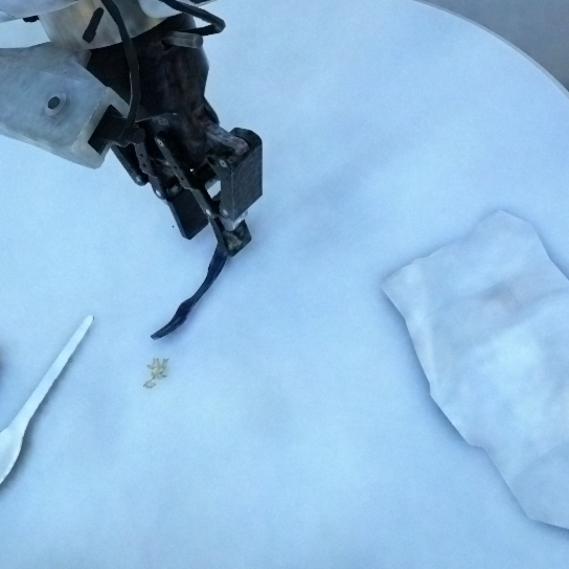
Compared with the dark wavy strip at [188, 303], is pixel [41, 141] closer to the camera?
yes

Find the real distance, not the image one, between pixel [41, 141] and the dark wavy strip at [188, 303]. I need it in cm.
approx. 21.0 cm

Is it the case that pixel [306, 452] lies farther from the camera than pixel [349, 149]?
no

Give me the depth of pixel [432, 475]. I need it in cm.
approx. 52.3 cm

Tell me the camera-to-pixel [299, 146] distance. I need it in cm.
approx. 70.1 cm

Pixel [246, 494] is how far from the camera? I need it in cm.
approx. 56.5 cm

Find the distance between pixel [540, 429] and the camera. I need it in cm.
approx. 49.8 cm

